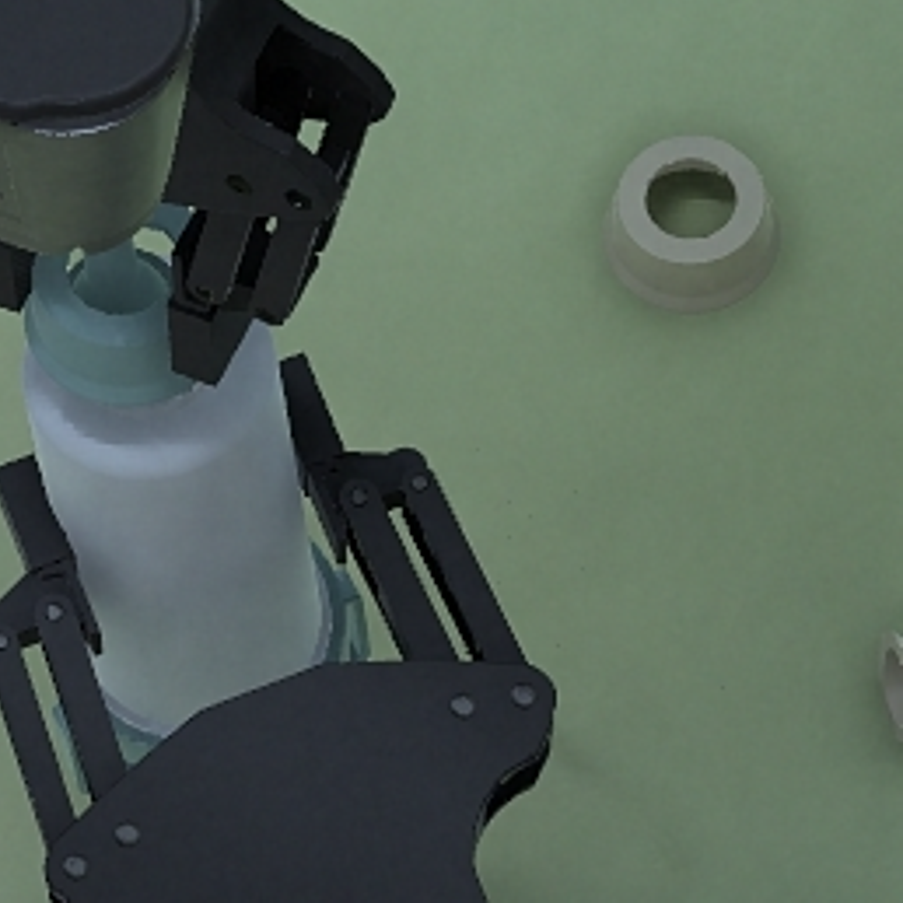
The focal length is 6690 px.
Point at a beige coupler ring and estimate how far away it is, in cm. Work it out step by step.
Location: (743, 264)
Edges: (602, 225), (780, 225)
Span in pixels = 780 − 602 = 178 px
Physical span ≈ 3.6 cm
Distance = focal length × physical span / span in pixels = 6690 × 3.6 / 178 = 135.3 cm
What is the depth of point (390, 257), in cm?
135.5
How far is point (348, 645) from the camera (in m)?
1.189
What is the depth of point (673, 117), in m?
1.362
